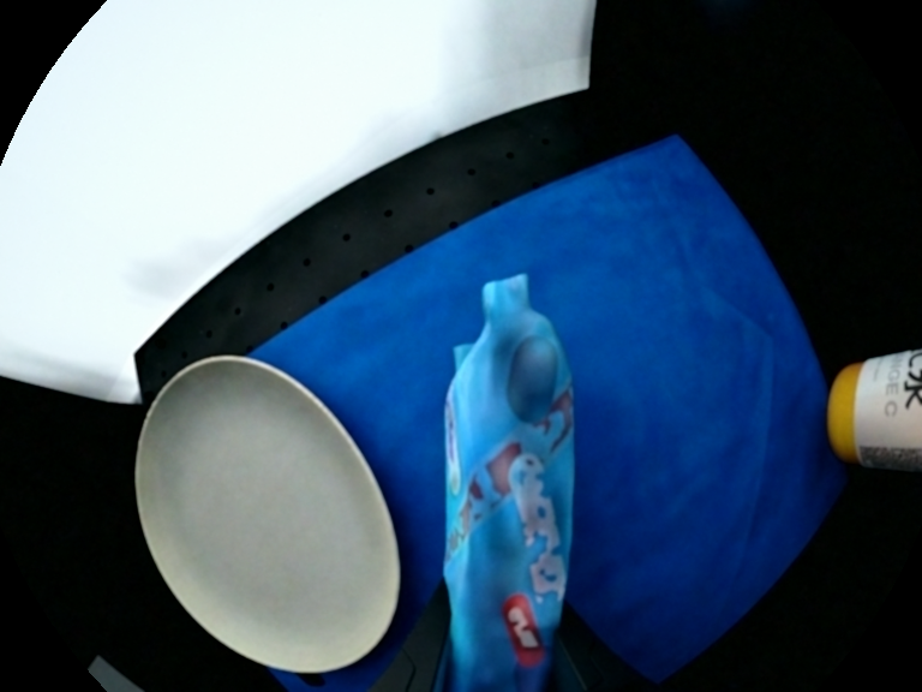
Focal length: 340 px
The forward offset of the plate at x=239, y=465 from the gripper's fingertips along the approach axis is 7.5 centimetres.
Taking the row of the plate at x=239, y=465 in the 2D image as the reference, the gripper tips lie below it.
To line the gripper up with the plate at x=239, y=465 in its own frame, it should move 14.7 centimetres left and 1.0 centimetres down.
